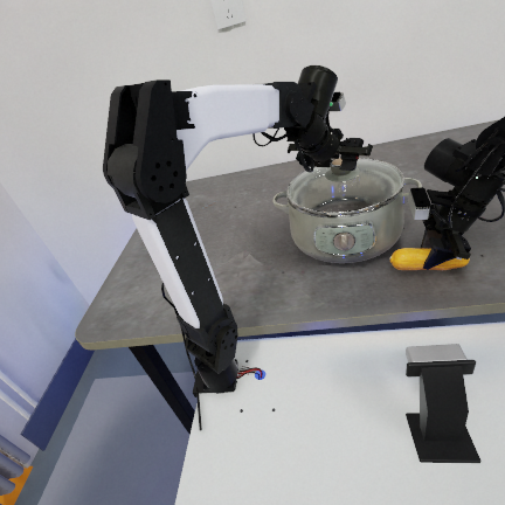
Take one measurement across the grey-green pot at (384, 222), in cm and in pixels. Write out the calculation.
True size ≈ 23.0 cm
Edge pixels: (290, 228), (403, 224)
Size in pixels = √((403 - 290)² + (228 - 224)²) = 113 px
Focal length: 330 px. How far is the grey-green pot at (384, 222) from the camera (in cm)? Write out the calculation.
Depth = focal length · true size / size in pixels = 330 · 23.0 / 113 = 67.2 cm
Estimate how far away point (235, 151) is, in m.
1.225
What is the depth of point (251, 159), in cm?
123.9
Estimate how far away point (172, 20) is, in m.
0.995
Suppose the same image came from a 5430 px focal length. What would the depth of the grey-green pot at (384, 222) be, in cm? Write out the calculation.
Depth = focal length · true size / size in pixels = 5430 · 23.0 / 113 = 1105.2 cm
